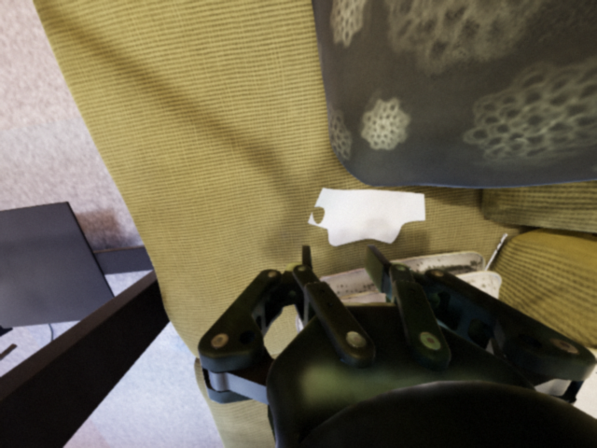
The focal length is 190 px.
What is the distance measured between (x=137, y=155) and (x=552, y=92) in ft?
1.375

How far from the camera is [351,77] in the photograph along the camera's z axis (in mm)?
201

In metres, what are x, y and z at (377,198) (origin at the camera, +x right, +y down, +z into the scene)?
(0.126, -0.041, 0.306)

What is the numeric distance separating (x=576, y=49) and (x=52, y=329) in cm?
168.1

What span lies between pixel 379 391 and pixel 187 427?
1.661 m

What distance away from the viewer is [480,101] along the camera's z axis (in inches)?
5.50

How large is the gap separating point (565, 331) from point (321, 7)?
1.531 ft

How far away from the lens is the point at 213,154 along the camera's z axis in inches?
11.05

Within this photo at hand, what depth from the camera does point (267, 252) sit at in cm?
33.3

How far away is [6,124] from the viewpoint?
655 millimetres

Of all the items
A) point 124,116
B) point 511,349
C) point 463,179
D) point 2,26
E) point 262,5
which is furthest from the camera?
point 2,26

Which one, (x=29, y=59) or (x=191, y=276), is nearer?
(x=191, y=276)

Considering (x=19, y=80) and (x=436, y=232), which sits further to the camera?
(x=19, y=80)

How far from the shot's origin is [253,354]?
68 millimetres

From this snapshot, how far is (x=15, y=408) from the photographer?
0.649 feet

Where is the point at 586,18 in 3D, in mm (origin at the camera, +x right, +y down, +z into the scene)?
(145, -104, 96)

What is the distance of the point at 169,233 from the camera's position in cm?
31.3
